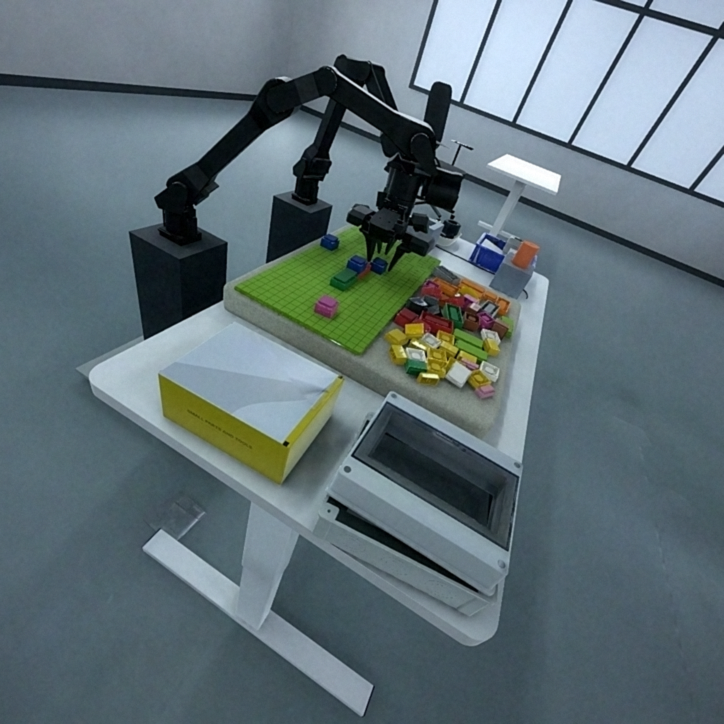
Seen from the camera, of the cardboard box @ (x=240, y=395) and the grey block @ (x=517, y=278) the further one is the grey block.
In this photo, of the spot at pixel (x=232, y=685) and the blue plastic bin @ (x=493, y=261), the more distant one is the blue plastic bin @ (x=493, y=261).
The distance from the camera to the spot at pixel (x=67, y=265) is 1792 mm.
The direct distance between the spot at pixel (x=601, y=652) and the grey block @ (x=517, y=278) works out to 1179 mm.
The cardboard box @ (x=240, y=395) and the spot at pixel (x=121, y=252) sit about 2047 mm from each other.
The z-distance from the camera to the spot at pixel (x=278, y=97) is 607 mm.
